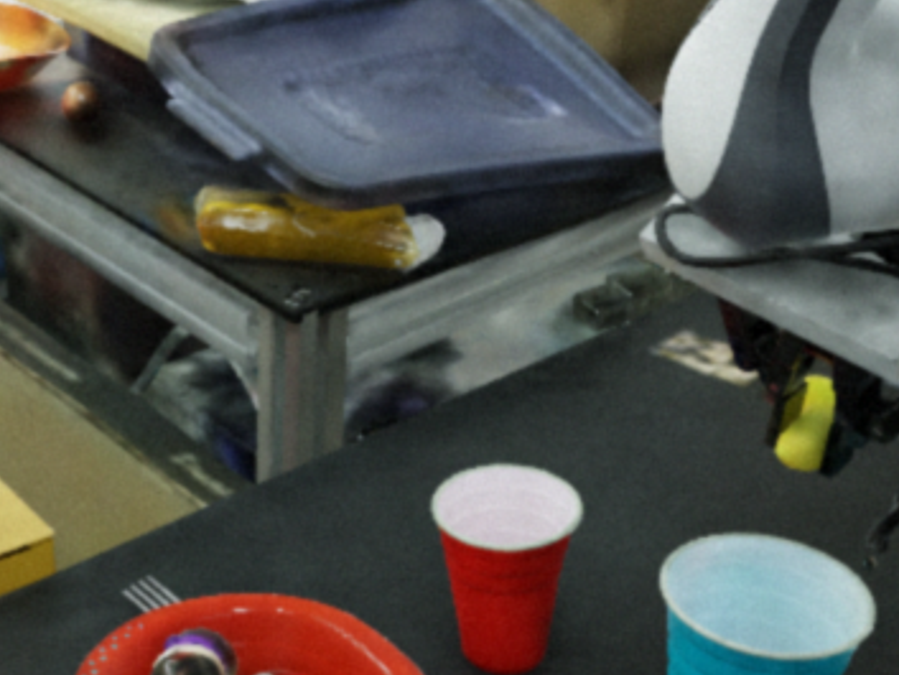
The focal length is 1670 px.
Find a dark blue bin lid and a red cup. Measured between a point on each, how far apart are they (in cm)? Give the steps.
Dark blue bin lid: at (502, 85), depth ≈ 131.3 cm
Red cup: at (513, 602), depth ≈ 87.7 cm
Difference across the image ≈ 37.0 cm
Depth difference = 131.3 − 87.7 = 43.6 cm
Total distance = √(difference across the image² + depth difference²) = √(37.0² + 43.6²) = 57.2 cm
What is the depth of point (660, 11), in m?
1.408
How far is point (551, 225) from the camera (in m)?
1.235
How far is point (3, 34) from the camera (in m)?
1.531
